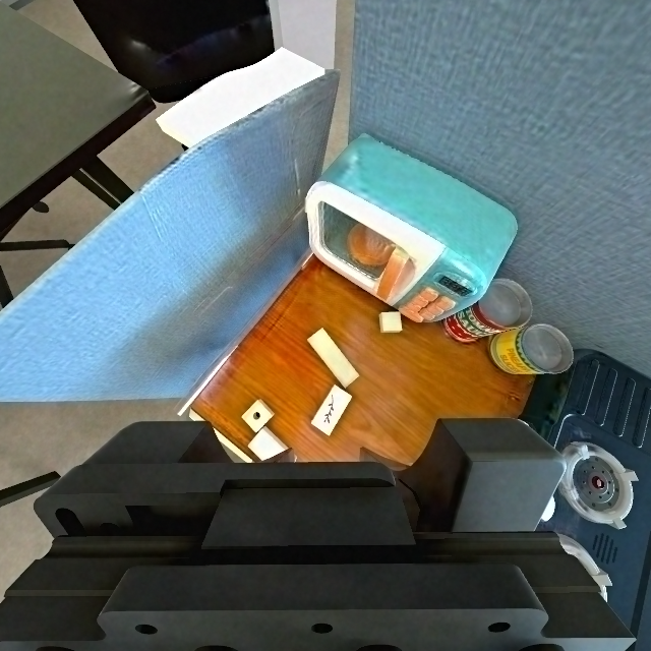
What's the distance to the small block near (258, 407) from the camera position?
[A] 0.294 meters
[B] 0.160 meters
[A] 0.294 meters
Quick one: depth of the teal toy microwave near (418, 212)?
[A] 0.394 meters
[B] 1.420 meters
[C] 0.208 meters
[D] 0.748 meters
[C] 0.208 meters
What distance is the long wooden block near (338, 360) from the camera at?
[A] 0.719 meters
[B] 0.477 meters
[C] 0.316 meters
[C] 0.316 meters
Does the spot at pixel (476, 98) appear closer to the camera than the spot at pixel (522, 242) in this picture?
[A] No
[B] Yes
[B] Yes
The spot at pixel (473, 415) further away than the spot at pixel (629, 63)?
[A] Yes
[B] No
[A] Yes
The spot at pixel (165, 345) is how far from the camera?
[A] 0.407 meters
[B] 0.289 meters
[A] 0.407 meters
